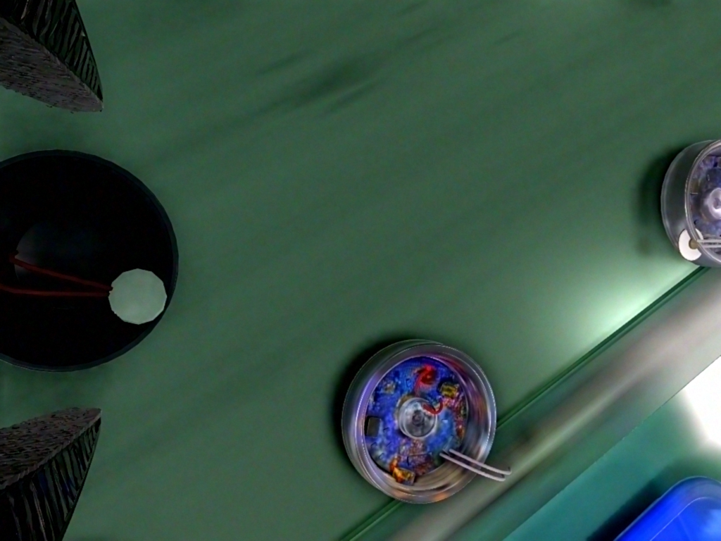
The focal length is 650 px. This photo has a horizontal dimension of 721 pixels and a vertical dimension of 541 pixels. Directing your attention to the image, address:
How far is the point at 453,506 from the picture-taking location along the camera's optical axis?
0.30 meters

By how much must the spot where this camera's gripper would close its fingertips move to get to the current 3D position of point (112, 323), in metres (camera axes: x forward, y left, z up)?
(0.010, 0.003, -0.020)

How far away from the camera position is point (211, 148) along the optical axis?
0.27m

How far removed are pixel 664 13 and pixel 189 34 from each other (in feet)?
0.84

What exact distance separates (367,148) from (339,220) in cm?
3.5

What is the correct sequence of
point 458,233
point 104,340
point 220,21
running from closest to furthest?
point 104,340
point 220,21
point 458,233

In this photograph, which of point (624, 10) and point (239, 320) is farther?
point (624, 10)

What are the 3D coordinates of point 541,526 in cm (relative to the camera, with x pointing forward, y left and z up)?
(32.2, -8.9, -12.6)

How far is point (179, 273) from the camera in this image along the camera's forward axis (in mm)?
263

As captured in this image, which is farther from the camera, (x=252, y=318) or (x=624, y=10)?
(x=624, y=10)

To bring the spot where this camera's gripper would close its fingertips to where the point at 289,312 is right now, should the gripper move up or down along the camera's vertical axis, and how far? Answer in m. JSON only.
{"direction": "down", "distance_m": 0.021}

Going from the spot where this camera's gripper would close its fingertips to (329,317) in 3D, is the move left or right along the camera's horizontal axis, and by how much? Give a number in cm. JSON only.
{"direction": "right", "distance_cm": 6.2}

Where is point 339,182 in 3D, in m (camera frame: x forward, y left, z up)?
(0.288, 0.009, 0.039)

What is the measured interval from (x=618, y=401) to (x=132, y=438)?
0.24m

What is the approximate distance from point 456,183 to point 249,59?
109 millimetres

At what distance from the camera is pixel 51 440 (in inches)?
6.01

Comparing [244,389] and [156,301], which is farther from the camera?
[244,389]

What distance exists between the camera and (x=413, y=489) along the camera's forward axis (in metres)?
0.28

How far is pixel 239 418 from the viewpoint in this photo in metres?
0.27

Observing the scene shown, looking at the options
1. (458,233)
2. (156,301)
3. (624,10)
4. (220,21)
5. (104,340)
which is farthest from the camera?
(624,10)

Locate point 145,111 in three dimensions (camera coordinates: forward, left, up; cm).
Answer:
(25.8, 8.5, 6.3)

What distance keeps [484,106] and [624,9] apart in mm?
104

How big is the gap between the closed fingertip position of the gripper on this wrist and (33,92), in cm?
5.3

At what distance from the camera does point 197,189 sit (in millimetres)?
265

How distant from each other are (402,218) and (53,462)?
0.619 ft

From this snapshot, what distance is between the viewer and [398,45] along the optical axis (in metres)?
0.30

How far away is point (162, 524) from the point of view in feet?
0.85
